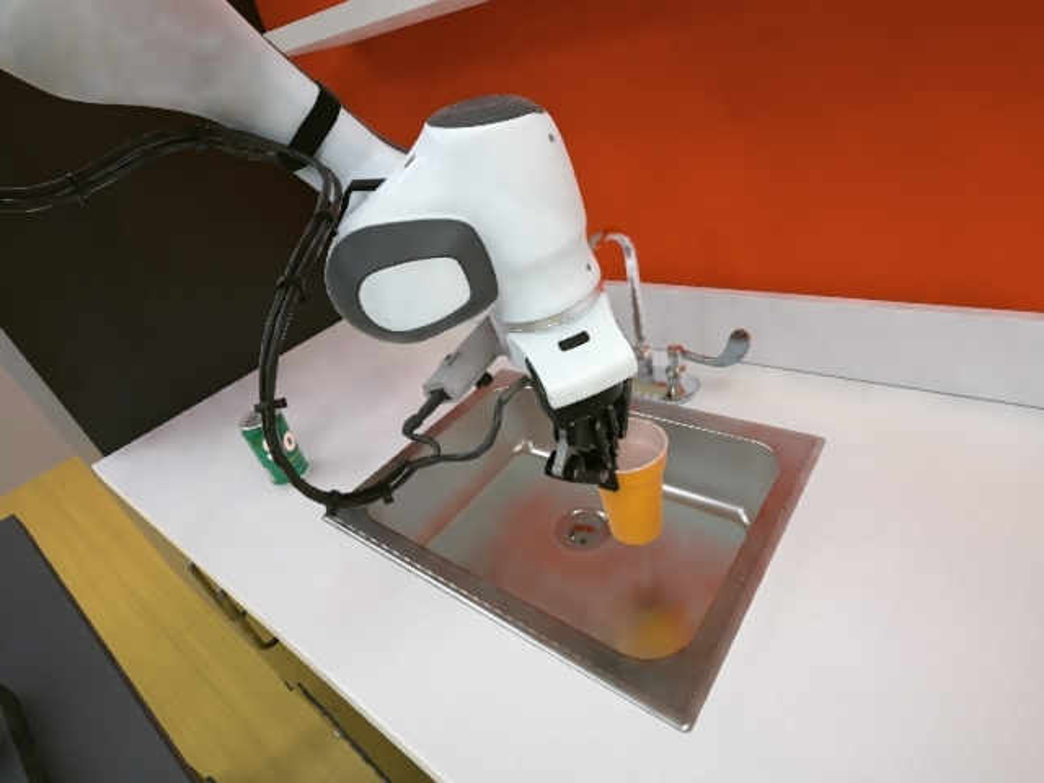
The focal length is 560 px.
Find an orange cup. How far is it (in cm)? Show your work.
Location: (637, 524)
Endpoints: (627, 543), (636, 419)
Apparent span = √((636 - 627)² + (543 - 419)²) = 124 px
Actual span ≈ 13.2 cm
Distance from the camera = focal length × actual span / apparent span = 560 × 13.2 / 124 = 59.6 cm
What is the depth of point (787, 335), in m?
0.712
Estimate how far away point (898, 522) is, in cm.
50.8
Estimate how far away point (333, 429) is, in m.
0.864
